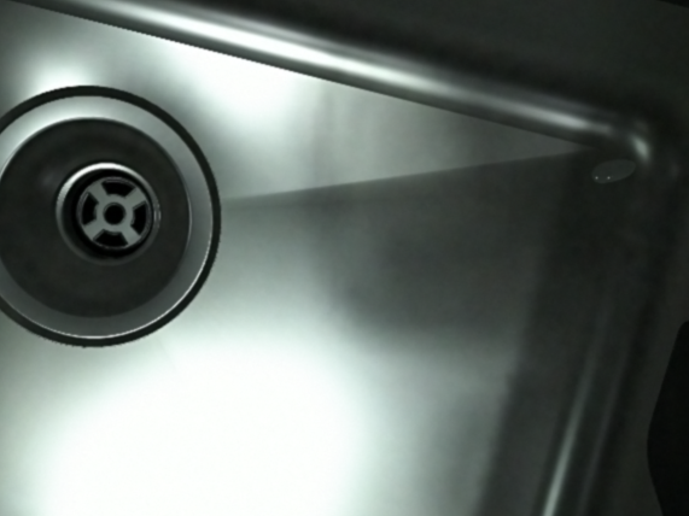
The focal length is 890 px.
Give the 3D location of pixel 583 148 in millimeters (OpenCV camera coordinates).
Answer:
(108, -49, 403)

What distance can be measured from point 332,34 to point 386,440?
0.187 meters

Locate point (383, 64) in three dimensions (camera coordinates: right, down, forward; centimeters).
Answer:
(1.7, -8.6, 39.5)

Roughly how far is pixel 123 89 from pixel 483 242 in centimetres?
17.8

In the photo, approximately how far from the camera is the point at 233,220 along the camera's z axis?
1.345 ft

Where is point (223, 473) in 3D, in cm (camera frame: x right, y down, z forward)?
(-5.7, 10.1, 41.8)

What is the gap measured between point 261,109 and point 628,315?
0.190m

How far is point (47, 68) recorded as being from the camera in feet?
1.314

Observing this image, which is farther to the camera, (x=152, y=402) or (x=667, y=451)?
(x=152, y=402)

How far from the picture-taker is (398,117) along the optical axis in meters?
0.401

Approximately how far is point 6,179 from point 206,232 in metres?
0.096

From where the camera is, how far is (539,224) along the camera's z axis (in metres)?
0.407

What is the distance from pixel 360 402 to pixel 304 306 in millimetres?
52

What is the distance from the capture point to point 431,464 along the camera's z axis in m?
0.417

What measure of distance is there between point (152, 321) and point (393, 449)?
0.127m

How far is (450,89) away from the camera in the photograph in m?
0.398

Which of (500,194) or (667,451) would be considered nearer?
(667,451)

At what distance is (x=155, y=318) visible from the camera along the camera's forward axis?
0.415m

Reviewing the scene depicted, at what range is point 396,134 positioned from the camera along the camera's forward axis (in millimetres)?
403

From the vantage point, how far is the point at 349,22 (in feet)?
1.261

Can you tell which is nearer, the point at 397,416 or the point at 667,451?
the point at 667,451
